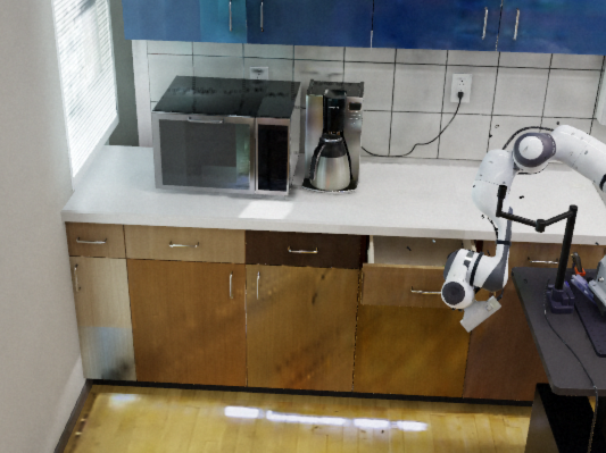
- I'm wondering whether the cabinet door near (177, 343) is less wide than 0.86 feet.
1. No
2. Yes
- 1
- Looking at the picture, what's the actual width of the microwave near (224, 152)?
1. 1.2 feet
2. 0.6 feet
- 1
